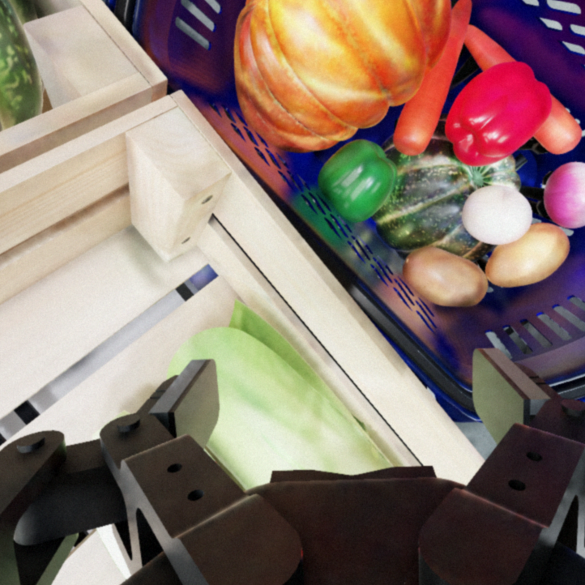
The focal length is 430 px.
Which object lies further away from the lens, the red pepper near column 478, row 140 or the orange pumpkin near column 349, row 27? The red pepper is deeper.
Next: depth of the round pink white vegetable near column 571, row 198 minus depth of the spot at pixel column 336, row 544. It's 30.9 cm deeper.
Which is closer to where the photo was taken from, the spot at pixel column 94, row 555 or the brown potato near column 518, row 270? Going with the spot at pixel column 94, row 555.
Quick check: how far is the orange pumpkin near column 349, row 27 from the brown potato near column 518, row 270? 26.5 cm
How far does the camera sit from the spot at pixel column 175, row 164? I'd say 19.2 cm.
Which of the two, the spot at pixel column 565, row 223 or the spot at pixel column 521, row 490, is further from the camera? The spot at pixel column 565, row 223 is deeper.
